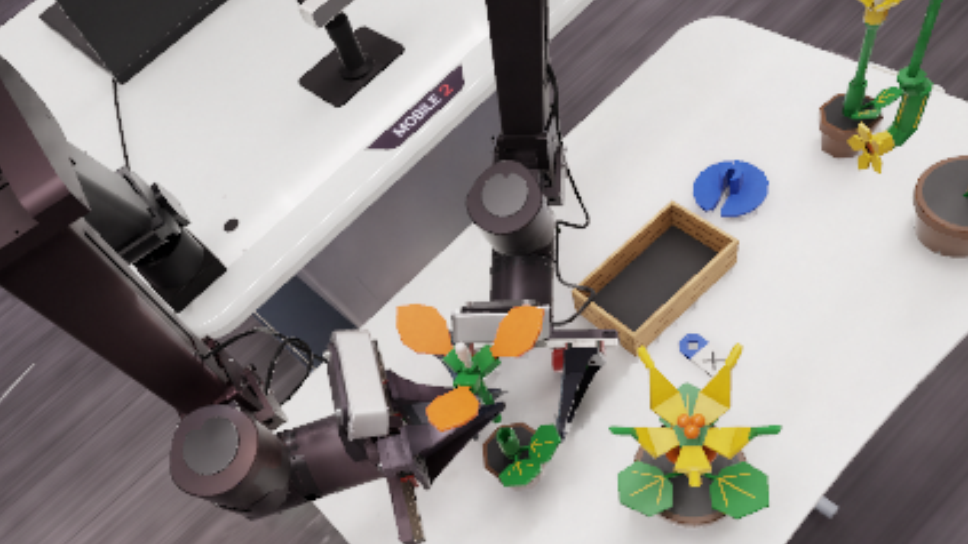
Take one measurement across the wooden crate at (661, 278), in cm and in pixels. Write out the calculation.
Actual size ≈ 8.8 cm
Opposite edges: (625, 240), (688, 308)
Size in the image = √((688 - 625)² + (308 - 240)²) = 93 px
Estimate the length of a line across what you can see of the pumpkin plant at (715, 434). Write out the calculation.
Actual size ≈ 9.0 cm
Opposite edges: (631, 437), (779, 433)
Size in the image = √((779 - 631)² + (437 - 433)²) = 148 px
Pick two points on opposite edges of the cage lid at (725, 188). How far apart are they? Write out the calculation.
Actual size ≈ 7.1 cm
Opposite edges: (693, 188), (768, 188)
Size in the image = 768 - 693 = 75 px
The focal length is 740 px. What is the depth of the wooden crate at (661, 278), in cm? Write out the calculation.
Depth = focal length × actual size / size in the image = 740 × 8.8 / 93 = 70.0 cm
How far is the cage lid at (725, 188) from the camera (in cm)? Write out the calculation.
Depth = focal length × actual size / size in the image = 740 × 7.1 / 75 = 70.1 cm
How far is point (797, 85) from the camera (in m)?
0.791
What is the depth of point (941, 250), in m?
0.648
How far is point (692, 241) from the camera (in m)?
0.725
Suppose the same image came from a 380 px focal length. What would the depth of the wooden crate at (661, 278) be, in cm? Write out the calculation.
Depth = focal length × actual size / size in the image = 380 × 8.8 / 93 = 36.0 cm
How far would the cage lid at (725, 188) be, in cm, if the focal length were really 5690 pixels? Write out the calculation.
Depth = focal length × actual size / size in the image = 5690 × 7.1 / 75 = 538.7 cm
